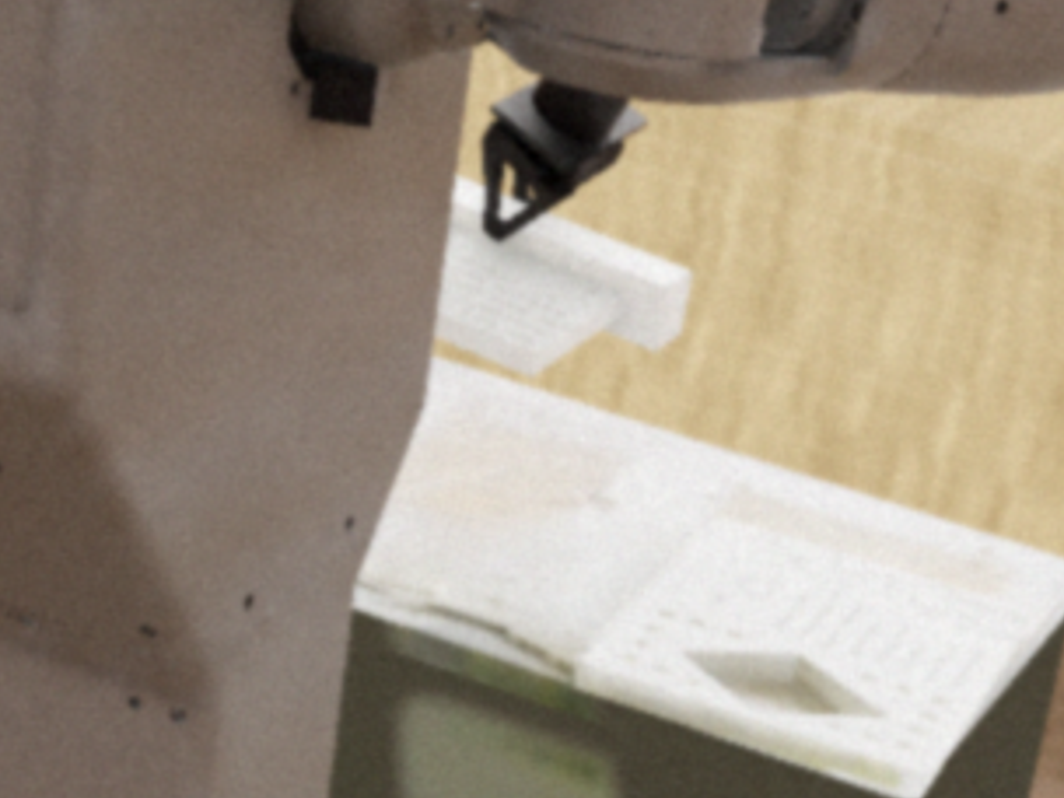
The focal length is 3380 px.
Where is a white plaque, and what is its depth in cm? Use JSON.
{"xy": [887, 624], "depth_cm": 211.7}
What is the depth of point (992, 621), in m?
2.143
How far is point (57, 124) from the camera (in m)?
1.285
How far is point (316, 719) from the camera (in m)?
1.693
